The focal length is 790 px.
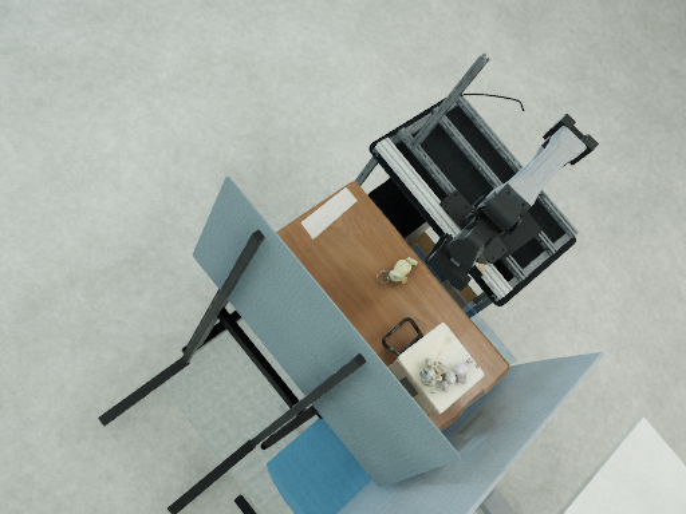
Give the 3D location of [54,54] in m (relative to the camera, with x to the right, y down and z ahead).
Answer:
(-0.931, -0.654, 2.543)

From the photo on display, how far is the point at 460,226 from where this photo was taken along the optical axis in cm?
194.1

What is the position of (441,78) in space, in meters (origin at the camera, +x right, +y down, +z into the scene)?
(0.383, -0.696, 3.070)

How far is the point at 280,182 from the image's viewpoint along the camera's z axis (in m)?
2.640

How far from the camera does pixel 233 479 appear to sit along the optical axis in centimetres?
221.0

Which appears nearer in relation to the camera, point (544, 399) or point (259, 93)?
point (544, 399)

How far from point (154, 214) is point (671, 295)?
1.959m

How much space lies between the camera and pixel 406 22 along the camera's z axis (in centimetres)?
312.5

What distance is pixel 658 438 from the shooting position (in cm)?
186.8

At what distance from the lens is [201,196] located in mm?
2522

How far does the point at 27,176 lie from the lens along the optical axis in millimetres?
2354

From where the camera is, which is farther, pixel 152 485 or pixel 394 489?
pixel 152 485

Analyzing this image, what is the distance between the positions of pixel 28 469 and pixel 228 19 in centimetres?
166.0

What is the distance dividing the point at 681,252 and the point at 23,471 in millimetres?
2501

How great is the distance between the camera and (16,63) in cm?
248.5

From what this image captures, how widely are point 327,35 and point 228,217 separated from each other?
157.2cm

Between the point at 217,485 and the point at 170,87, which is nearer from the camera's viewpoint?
the point at 217,485
